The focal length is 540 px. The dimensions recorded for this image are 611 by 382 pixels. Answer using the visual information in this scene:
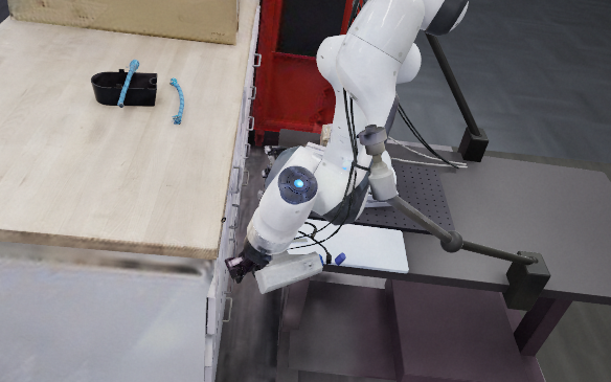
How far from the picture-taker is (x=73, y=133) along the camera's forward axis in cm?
137.0

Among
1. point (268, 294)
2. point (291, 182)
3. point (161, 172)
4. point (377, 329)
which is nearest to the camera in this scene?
point (291, 182)

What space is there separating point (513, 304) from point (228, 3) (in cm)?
128.0

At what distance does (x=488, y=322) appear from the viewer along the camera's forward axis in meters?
1.93

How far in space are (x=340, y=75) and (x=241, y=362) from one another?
1.27m

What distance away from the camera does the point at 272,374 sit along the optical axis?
6.137 feet

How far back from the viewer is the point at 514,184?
171.6cm

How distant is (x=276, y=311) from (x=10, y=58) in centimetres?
124.7

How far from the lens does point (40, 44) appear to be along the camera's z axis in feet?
5.67

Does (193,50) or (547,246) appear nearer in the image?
(547,246)

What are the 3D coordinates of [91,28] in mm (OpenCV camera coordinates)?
(-729, -551, 1864)

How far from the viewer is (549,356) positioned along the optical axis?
2.10m

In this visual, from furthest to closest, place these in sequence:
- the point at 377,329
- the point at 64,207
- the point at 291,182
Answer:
the point at 377,329, the point at 64,207, the point at 291,182

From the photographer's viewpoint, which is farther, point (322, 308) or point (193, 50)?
point (322, 308)

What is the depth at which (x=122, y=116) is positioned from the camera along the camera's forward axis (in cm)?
146.1

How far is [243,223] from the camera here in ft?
8.11

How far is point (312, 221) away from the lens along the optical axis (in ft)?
4.65

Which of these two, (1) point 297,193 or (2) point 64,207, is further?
(2) point 64,207

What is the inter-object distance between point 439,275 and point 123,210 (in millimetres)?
763

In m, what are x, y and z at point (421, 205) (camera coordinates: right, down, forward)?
(0.326, 0.042, 1.536)

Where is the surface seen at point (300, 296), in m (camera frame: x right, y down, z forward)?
(-0.016, 0.349, 1.781)

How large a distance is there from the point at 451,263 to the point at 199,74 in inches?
37.37

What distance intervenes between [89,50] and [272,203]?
1.15m
